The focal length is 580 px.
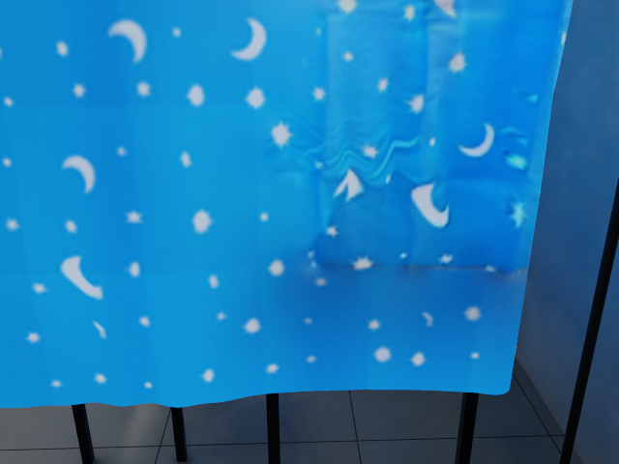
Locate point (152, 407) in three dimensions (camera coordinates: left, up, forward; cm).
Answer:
(52.2, -58.3, 191.6)

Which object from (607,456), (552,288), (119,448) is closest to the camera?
(607,456)

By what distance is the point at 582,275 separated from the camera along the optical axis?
1674mm

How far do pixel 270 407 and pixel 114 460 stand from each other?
0.61 meters

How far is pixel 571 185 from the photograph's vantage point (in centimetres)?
173.5

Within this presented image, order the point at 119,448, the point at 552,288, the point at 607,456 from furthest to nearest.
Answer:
1. the point at 552,288
2. the point at 119,448
3. the point at 607,456

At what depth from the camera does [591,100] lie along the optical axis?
63.46 inches

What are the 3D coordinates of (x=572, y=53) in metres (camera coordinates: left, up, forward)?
(-0.782, 0.531, 1.718)

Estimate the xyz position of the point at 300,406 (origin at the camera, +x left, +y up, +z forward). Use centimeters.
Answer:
(3.1, -58.1, 192.0)

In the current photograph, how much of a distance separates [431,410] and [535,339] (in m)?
0.45

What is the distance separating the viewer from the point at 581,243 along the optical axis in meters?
1.68

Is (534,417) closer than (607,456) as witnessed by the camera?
No

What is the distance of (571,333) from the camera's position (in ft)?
5.74

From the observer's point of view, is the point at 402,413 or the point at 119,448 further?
the point at 402,413

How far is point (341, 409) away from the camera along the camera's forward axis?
75.03 inches

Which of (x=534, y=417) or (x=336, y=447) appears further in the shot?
(x=534, y=417)

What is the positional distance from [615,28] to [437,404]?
1240 millimetres

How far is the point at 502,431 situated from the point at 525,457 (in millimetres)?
116

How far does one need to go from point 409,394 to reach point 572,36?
1249 mm

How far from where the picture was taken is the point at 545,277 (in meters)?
1.92

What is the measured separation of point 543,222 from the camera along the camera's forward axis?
193.2 cm

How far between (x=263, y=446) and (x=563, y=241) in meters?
1.12

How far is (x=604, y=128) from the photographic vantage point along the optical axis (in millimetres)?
1550
